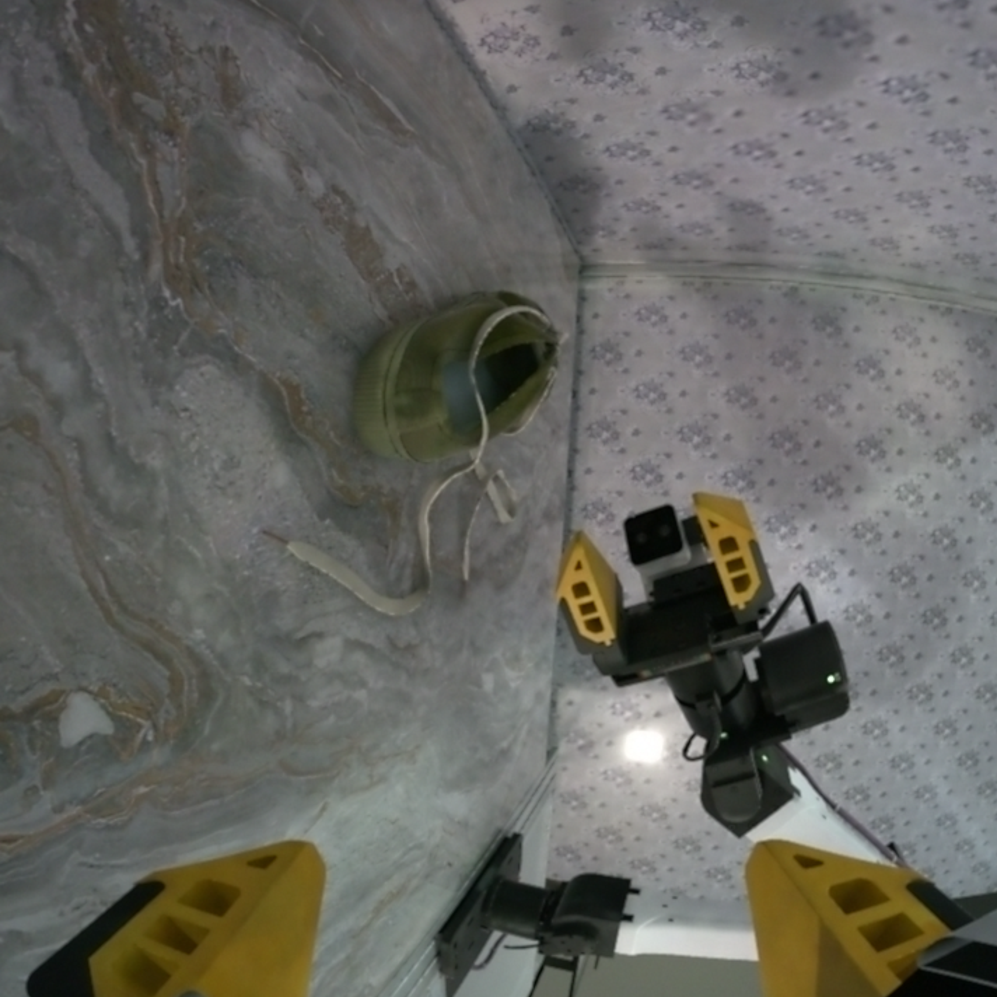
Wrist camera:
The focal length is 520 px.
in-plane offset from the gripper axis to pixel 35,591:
14.3 cm to the left, 4.8 cm up.
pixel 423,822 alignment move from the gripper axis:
8.5 cm to the left, 23.0 cm down.
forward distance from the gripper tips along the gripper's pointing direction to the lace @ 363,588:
16.8 cm.
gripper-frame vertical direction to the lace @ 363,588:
Down.
